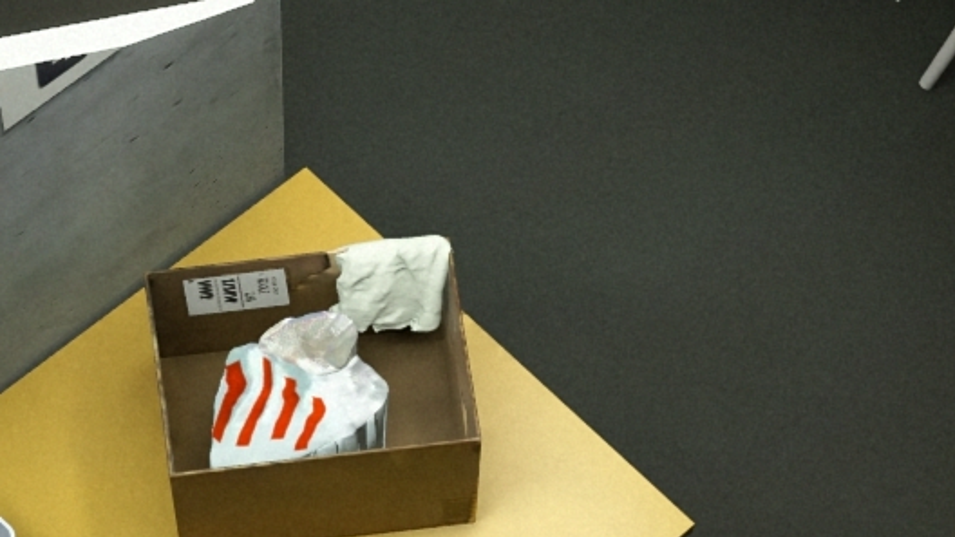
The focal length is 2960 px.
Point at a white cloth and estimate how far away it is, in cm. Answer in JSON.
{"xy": [395, 273], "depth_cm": 457.3}
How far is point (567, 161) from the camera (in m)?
5.904
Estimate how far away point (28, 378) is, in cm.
470.6
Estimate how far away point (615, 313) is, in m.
5.738
